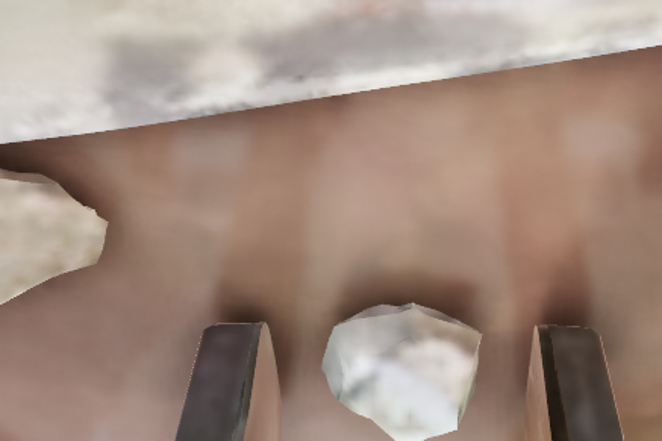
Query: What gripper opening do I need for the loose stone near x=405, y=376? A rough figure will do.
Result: 2cm
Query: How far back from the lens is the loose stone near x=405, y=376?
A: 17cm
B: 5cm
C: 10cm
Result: C
